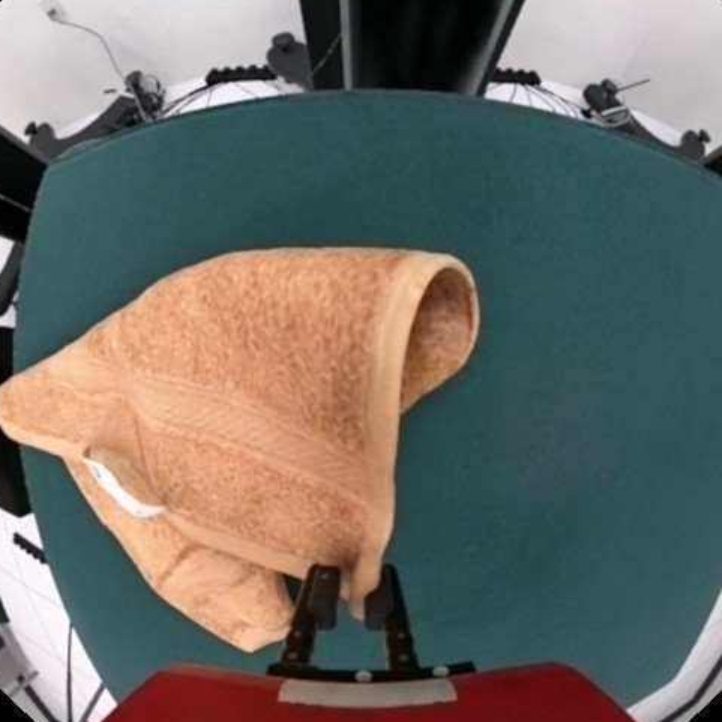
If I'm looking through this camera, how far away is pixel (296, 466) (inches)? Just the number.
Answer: 4.9
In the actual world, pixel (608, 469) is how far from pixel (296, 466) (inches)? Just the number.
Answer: 8.3
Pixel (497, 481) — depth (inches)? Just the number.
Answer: 7.4
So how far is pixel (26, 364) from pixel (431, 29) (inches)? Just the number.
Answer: 19.7
